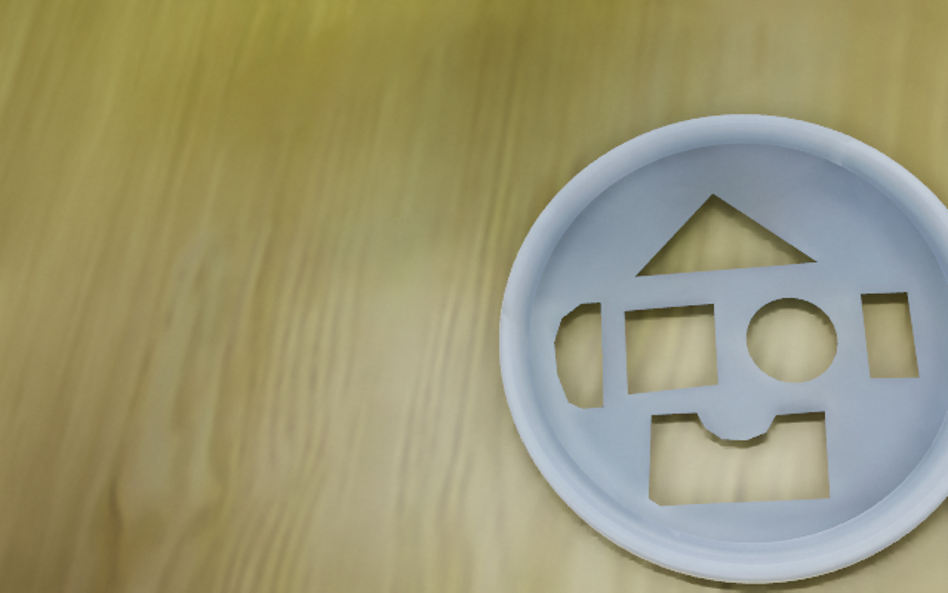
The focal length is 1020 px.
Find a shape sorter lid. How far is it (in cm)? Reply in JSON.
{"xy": [637, 194], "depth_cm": 43.1}
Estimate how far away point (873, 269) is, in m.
0.401
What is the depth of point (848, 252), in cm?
40.5
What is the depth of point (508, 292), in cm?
42.0
